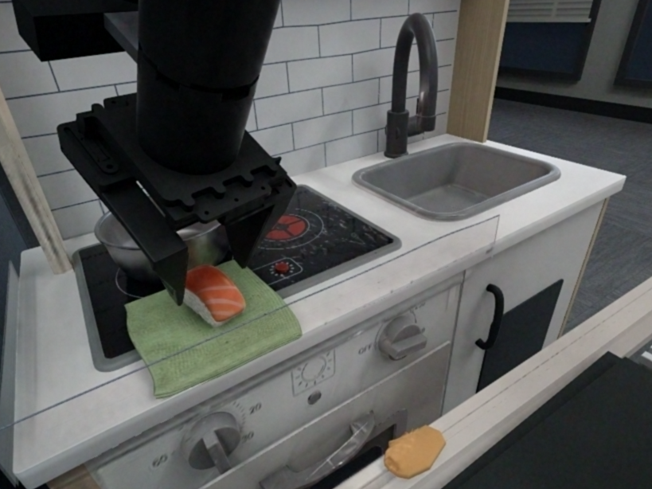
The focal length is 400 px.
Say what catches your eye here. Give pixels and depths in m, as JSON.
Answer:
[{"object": "oven knob", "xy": [216, 438], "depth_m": 0.274}]

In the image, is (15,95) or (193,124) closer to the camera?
(193,124)

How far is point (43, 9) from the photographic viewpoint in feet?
0.66

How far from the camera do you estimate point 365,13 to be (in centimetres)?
52.6

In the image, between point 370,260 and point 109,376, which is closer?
point 109,376

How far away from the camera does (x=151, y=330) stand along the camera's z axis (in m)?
0.29

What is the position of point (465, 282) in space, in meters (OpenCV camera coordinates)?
(0.142, 0.038, 0.415)

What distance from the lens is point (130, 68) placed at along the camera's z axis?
0.40 meters

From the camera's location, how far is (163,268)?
0.715 feet

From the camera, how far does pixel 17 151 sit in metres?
0.32

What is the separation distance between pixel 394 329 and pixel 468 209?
6.61 inches

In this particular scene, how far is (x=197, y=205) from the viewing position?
0.704 ft

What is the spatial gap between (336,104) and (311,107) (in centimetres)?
4.0

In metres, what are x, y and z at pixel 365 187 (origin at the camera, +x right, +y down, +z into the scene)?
(0.049, -0.072, 0.511)

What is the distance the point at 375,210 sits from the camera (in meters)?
0.46

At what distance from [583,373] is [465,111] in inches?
20.05

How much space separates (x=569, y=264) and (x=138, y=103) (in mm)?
558

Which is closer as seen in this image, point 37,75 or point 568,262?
point 37,75
